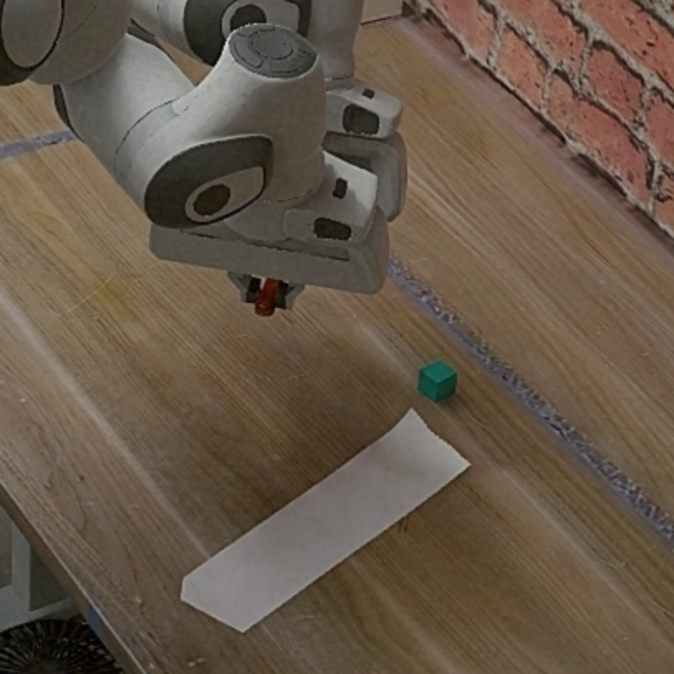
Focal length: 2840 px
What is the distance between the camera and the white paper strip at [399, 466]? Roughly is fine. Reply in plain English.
About 2.5m from the camera.

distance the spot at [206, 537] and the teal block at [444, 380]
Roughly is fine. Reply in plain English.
About 0.3m apart.

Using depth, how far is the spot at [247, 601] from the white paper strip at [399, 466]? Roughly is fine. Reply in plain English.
Roughly 0.2m in a straight line.

